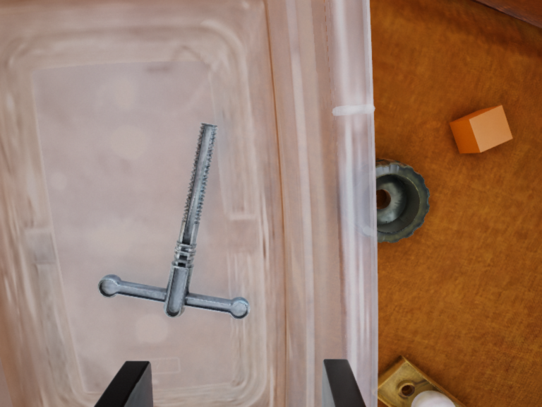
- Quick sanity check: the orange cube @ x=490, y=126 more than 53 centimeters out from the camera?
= nope
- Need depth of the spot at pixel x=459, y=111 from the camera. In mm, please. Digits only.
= 278
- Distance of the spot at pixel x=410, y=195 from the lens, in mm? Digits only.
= 268
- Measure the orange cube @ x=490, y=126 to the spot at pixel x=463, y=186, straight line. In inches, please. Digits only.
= 2.0
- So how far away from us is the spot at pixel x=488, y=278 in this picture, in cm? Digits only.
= 30.2
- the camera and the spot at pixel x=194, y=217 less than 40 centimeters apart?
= yep
